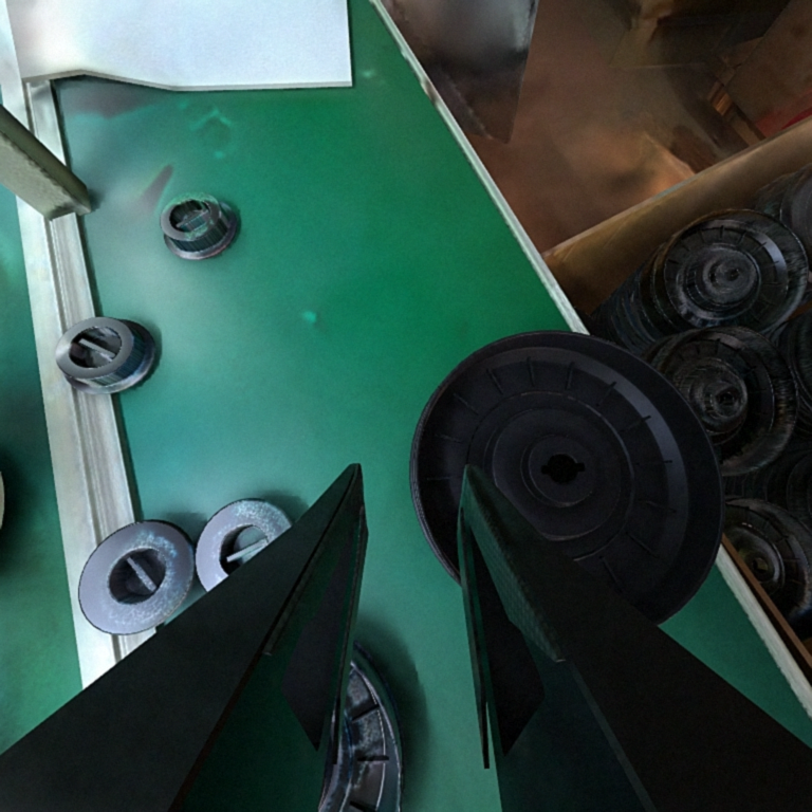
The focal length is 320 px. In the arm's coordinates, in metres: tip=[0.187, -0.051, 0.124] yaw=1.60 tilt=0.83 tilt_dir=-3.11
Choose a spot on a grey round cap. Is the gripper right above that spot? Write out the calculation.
Grey round cap: at (115, 595)
Where the gripper would land: (410, 484)
Error right in the image ≈ -0.163 m
Error up in the image ≈ -0.060 m
Image right, in the arm's axes = (cos(yaw), sin(yaw)) = (cos(1.60), sin(1.60)) = (-0.029, 1.000)
Image up, in the arm's axes = (-sin(yaw), cos(yaw)) = (-1.000, -0.029)
Move = error right * image right + error up * image up = -0.163 * (-0.029, 1.000) + (-0.060) * (-1.000, -0.029) = (0.065, -0.161) m
New position = tip + move = (0.187, -0.051) + (0.065, -0.161) = (0.252, -0.212) m
Distance to move = sqrt(0.065^2 + (-0.161)^2) = 0.174 m
Lined up (within 0.02 m)? 0.174 >= 0.02, so no
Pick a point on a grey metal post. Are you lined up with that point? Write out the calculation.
Grey metal post: at (23, 178)
Where the gripper would land: (410, 484)
Error right in the image ≈ -0.282 m
Error up in the image ≈ 0.214 m
Image right, in the arm's axes = (cos(yaw), sin(yaw)) = (cos(1.60), sin(1.60)) = (-0.029, 1.000)
Image up, in the arm's axes = (-sin(yaw), cos(yaw)) = (-1.000, -0.029)
Move = error right * image right + error up * image up = -0.282 * (-0.029, 1.000) + 0.214 * (-1.000, -0.029) = (-0.206, -0.288) m
New position = tip + move = (0.187, -0.051) + (-0.206, -0.288) = (-0.019, -0.339) m
Distance to move = sqrt((-0.206)^2 + (-0.288)^2) = 0.354 m
Lined up (within 0.02 m)? 0.354 >= 0.02, so no
